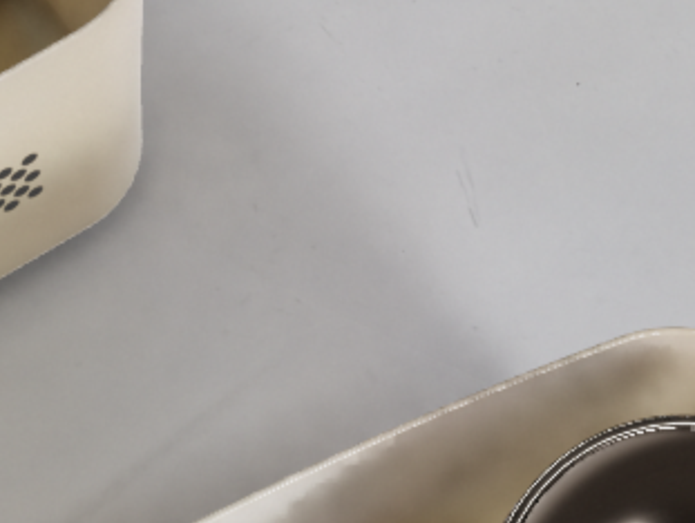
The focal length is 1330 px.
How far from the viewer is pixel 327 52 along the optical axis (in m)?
0.574

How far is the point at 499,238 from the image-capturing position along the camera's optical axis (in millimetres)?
541

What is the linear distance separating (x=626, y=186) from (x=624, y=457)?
22.8 centimetres

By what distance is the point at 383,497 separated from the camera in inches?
15.00

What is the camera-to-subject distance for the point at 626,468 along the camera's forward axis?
35.4 cm

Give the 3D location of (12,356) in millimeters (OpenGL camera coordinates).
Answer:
(-126, -36, -500)

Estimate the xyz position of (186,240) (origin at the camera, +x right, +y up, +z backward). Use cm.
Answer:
(-6.4, 0.9, -52.8)

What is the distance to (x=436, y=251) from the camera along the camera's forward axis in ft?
1.758

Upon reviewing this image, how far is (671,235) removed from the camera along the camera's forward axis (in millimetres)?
549

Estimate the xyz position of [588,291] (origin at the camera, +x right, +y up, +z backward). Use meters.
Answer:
(0.097, -0.012, -0.534)

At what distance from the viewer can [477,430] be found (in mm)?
371

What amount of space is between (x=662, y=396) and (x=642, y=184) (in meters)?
0.178

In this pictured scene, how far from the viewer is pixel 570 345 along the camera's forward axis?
522mm

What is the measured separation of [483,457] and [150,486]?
0.475 ft

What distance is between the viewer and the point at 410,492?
0.389 metres

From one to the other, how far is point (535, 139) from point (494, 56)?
4.5cm
